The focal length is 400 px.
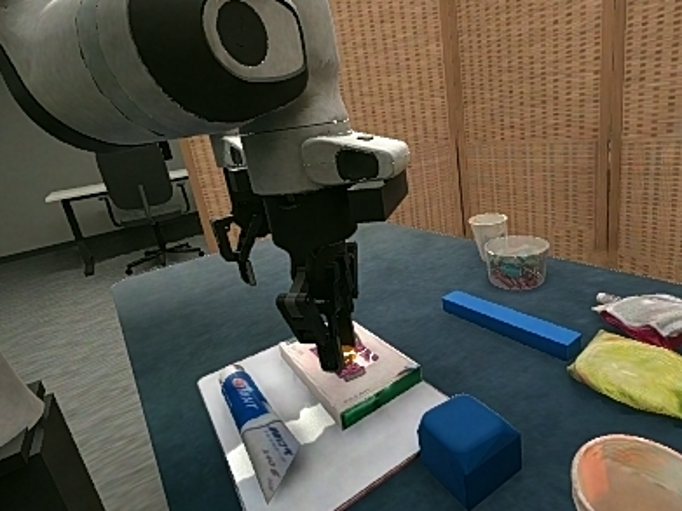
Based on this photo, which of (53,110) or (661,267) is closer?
(53,110)

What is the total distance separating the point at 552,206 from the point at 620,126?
0.935 ft

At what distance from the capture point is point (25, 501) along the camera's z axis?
51.4cm

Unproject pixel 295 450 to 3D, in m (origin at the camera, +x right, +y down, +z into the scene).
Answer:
(-0.039, 0.182, 0.394)

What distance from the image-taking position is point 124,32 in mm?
193

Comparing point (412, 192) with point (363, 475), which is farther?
point (412, 192)

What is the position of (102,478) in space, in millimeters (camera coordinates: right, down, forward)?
(-784, 740, 1474)

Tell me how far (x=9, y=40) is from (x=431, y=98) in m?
1.235

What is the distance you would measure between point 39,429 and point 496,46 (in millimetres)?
1281

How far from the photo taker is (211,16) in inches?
7.86

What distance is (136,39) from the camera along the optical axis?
19.3cm

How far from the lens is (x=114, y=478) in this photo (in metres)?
1.462

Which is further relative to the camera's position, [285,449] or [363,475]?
[285,449]

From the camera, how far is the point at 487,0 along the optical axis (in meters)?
1.068

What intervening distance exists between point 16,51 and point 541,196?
1169mm

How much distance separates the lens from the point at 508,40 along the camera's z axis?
1.052 meters

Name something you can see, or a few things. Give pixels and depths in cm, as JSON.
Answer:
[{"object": "white cup", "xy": [635, 473], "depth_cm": 24.1}, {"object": "yellow green snack bag", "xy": [597, 367], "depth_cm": 38.8}, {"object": "blue block", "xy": [471, 471], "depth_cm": 31.1}]

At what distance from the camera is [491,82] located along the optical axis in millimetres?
1142
